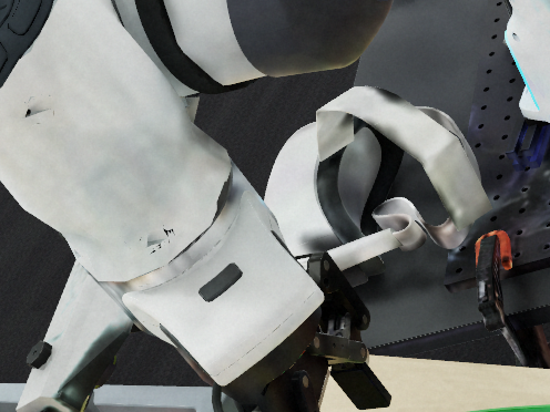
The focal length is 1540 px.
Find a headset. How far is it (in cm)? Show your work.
Pixel: (330, 204)
Edge pixels: (330, 102), (406, 251)
Size in the image = √((406 - 330)² + (251 - 102)²) = 167 px
Actual size ≈ 13.2 cm
Depth = focal length · actual size / size in the image = 1540 · 13.2 / 167 = 121.7 cm
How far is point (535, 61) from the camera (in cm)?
120.5
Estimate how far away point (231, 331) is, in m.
0.689
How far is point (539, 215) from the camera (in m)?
1.238
